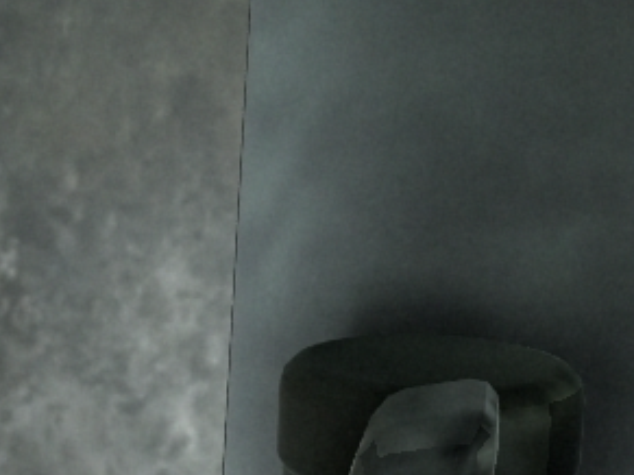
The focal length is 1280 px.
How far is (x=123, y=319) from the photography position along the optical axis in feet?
3.915

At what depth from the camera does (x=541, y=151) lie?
186mm

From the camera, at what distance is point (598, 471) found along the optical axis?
19.0 cm

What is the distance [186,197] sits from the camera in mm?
1173

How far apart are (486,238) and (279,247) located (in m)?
0.031

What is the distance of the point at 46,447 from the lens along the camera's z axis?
1216 mm

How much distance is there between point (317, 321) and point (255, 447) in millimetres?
22

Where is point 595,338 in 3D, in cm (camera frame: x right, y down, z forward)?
(4.1, 1.5, 18.8)

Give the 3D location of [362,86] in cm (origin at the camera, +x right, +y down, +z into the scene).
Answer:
(0.7, -2.2, 18.8)

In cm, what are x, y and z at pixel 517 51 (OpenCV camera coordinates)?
(2.9, -2.7, 18.5)

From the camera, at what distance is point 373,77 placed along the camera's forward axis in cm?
18.8

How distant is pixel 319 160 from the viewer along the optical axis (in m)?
0.190

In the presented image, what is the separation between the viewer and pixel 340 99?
188 mm

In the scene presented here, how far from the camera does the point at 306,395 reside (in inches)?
6.26
